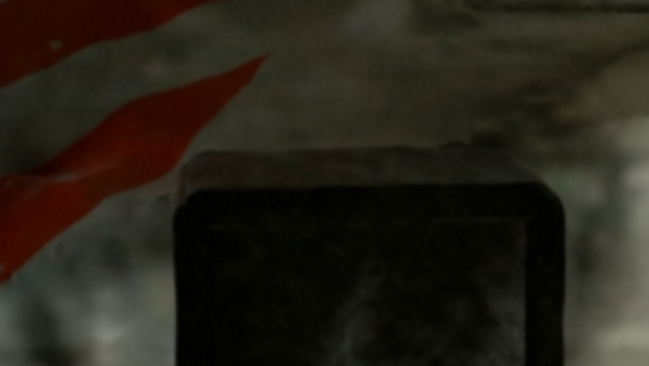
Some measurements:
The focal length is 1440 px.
Query: Measure how far the spot at (59, 20) and the spot at (68, 272) are from each other. In cm, please.
Result: 6.5 centimetres
Query: So is the spot at (369, 314) further from the camera than 40 centimetres, would you say? Answer yes or no.
Result: no
Query: How far from the spot at (109, 231) is the spot at (620, 223)? In cm, please.
Result: 7.5 centimetres
Query: I'm checking: the spot at (138, 316) further than 40 centimetres from the camera? Answer yes or no.
Result: no
Query: distance camera the spot at (620, 223)
In cm, please.
Result: 21.4 centimetres
Query: Is the spot at (59, 20) nearer the camera than the spot at (109, 231) is? Answer yes or no.
Result: no
Query: The spot at (99, 134) from the spot at (369, 314), distance? In cm, please.
Result: 7.1 centimetres
